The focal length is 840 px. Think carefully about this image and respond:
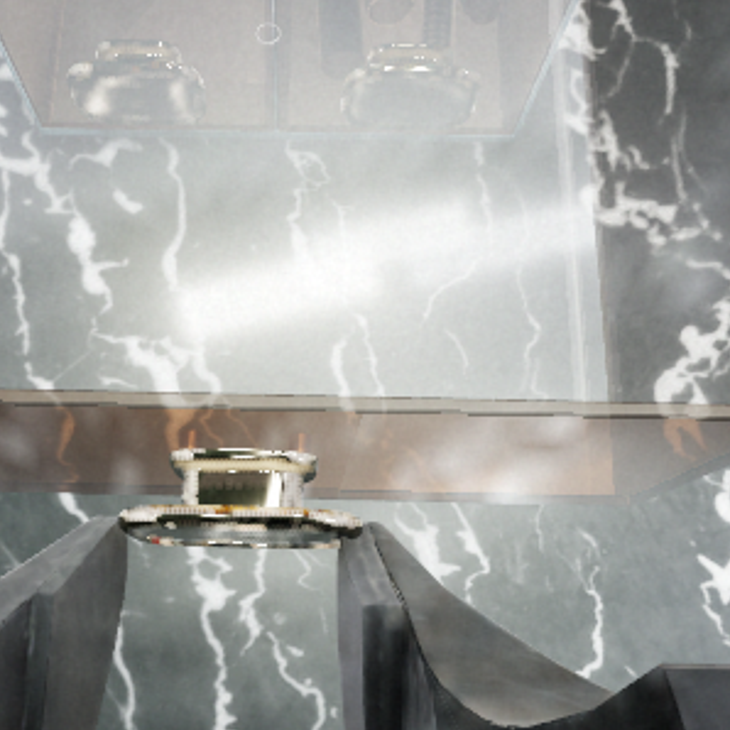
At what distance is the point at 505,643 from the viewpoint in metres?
0.090

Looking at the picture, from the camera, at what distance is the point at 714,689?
3.5cm

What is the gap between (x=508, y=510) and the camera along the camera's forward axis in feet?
0.843

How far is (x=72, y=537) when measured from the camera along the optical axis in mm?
125

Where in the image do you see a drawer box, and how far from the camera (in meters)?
(336, 79), 0.206 meters

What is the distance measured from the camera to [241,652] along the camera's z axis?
235 mm

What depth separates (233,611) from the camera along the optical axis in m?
0.239

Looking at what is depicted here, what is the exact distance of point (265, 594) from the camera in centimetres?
24.2
